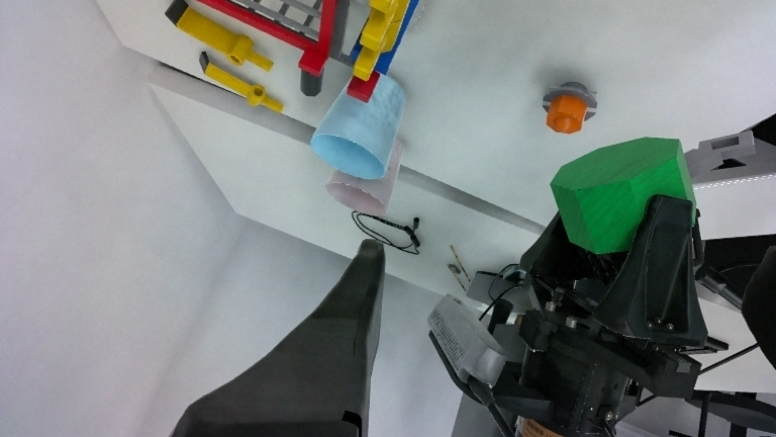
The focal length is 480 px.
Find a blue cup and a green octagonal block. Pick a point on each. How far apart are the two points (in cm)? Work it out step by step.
Blue cup: pixel (354, 130), depth ≈ 41.5 cm
Green octagonal block: pixel (617, 200), depth ≈ 24.9 cm
Gap in the image plane ≈ 16.2 cm
Depth gap = 41.5 - 24.9 = 16.6 cm
Straight-line distance = sqrt(gap in the image plane^2 + depth gap^2) = sqrt(16.2^2 + 16.6^2) = 23.2 cm
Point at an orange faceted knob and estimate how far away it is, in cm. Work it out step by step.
Position in the image: (577, 108)
Edge pixels: (543, 108), (597, 108)
Size in the image = 597 - 543 = 54 px
Real size ≈ 4.0 cm
Depth = focal length * real size / size in the image = 480 * 4.0 / 54 = 35.6 cm
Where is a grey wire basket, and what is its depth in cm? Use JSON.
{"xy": [312, 53], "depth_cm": 33.9}
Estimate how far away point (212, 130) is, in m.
0.77
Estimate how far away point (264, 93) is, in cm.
56.3
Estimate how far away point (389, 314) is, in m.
1.35
